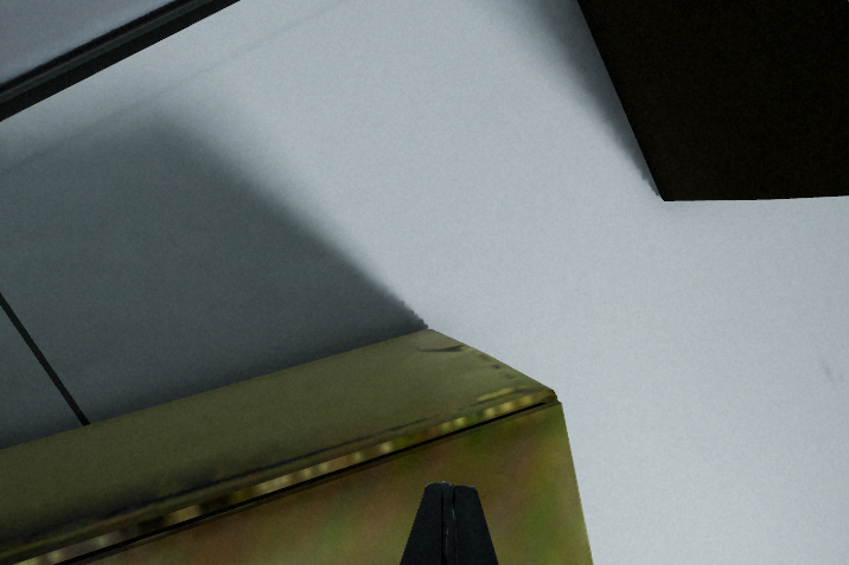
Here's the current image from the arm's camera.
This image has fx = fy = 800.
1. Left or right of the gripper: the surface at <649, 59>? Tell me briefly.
right
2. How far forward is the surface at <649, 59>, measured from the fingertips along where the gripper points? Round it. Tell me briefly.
Still 22 centimeters.
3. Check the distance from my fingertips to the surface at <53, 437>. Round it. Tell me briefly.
21 centimeters from the fingertips.
